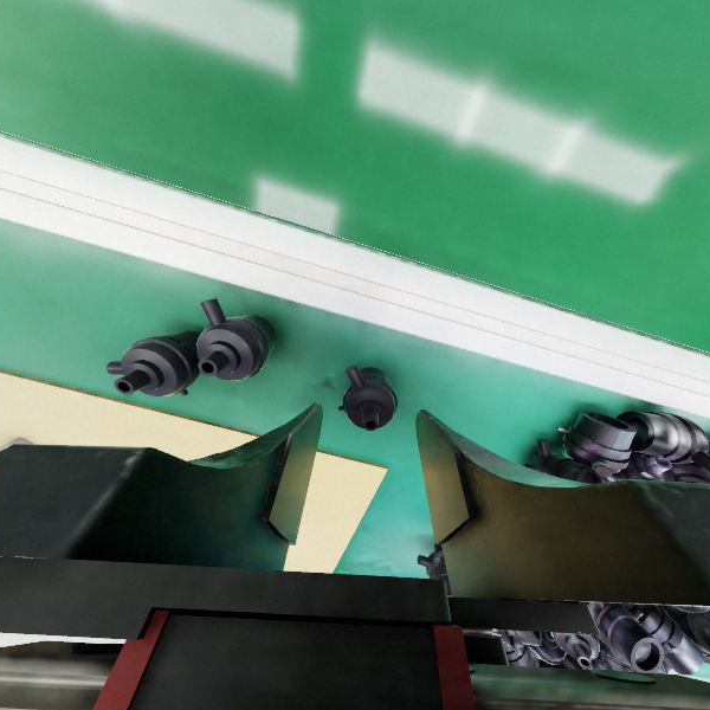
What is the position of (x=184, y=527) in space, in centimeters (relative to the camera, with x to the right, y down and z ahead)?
(-2.9, 3.0, 4.1)

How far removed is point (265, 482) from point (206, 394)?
0.136m

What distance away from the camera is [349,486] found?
20.5 cm

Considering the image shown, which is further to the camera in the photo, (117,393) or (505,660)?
(117,393)

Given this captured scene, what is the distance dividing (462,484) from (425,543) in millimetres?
225

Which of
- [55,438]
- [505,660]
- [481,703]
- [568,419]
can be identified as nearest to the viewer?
[481,703]

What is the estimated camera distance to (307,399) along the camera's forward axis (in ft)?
0.581

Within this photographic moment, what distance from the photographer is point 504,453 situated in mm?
186

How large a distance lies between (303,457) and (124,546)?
0.261 ft

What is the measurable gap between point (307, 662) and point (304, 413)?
10.3 cm

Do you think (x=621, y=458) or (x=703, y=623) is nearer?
(x=621, y=458)

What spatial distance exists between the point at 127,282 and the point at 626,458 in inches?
13.28

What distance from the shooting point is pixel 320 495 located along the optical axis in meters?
0.211

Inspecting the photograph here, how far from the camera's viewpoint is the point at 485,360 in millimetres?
157

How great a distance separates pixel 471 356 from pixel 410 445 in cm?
8.7

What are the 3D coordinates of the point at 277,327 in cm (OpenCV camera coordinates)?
(-5.0, -1.7, 15.8)

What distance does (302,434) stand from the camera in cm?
10.2

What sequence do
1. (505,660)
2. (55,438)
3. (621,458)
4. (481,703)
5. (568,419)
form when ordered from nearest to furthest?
(481,703) < (505,660) < (621,458) < (568,419) < (55,438)

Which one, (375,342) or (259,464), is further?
(375,342)

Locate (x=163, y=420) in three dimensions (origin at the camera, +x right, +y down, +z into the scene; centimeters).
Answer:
(-14.7, 5.3, 18.8)

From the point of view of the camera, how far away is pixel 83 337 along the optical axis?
0.555ft

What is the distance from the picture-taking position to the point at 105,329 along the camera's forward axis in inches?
6.53

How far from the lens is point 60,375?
182mm
